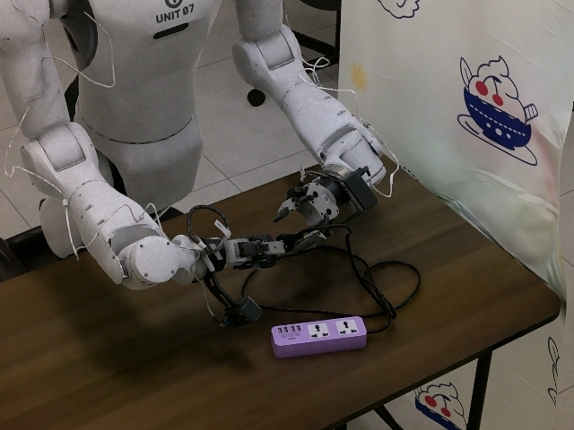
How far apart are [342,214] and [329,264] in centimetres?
15.5

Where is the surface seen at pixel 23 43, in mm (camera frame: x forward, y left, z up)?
(2045, 431, 281)

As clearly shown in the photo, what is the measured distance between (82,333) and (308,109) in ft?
1.95

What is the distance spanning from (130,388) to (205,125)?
2019mm

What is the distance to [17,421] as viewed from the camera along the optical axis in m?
2.00

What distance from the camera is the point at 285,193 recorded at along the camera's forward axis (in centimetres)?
248.7

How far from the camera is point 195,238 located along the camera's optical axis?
1.98 meters

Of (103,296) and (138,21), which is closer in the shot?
(138,21)

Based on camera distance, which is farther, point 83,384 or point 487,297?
point 487,297

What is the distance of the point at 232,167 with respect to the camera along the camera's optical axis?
3.82 m

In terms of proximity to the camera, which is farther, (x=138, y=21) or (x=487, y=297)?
(x=487, y=297)

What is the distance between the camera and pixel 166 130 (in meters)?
2.33

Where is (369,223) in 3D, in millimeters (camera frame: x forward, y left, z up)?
(2418, -159, -16)

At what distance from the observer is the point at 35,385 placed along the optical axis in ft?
6.75

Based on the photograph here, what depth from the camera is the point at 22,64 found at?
2070 mm

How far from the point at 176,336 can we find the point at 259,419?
0.791 ft

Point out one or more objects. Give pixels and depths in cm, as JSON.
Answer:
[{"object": "black power cord", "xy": [384, 305], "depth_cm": 217.8}, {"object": "purple power strip", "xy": [295, 338], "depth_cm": 211.4}]

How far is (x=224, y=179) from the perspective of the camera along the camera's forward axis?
148.36 inches
